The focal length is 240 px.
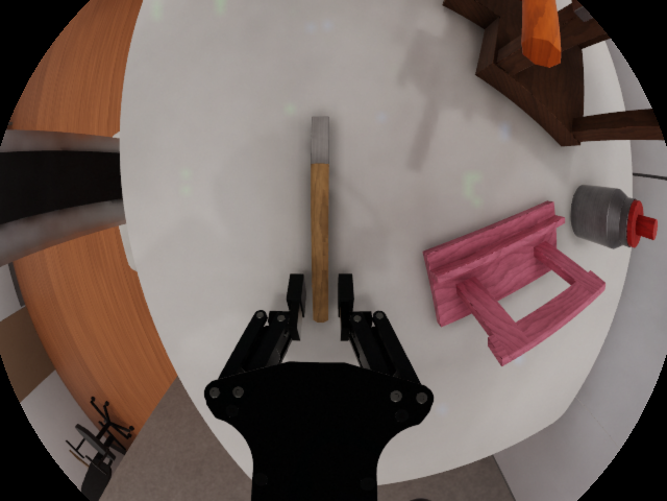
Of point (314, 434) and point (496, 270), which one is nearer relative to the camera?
point (314, 434)

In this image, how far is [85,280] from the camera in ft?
3.133

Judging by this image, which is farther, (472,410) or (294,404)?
(472,410)

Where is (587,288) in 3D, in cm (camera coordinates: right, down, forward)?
(16.0, 2.4, 8.9)

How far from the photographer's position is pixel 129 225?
5.60 inches

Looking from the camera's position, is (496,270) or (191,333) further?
(191,333)

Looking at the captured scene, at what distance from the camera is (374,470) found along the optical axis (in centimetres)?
5.6

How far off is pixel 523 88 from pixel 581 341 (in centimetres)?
32.4

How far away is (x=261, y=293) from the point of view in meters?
0.156

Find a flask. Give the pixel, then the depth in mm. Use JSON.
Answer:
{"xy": [599, 219], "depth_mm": 106}

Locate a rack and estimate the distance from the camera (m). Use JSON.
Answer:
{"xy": [528, 256], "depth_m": 0.141}

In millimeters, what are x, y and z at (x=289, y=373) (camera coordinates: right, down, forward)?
(-17, 48, 84)

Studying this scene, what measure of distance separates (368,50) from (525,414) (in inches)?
18.36

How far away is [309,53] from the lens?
115 mm

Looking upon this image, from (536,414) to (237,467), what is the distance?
0.836 meters

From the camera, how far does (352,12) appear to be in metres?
0.106

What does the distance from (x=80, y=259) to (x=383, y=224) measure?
1.810m

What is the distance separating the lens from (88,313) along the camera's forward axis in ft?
3.353

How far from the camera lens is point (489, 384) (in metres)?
0.187
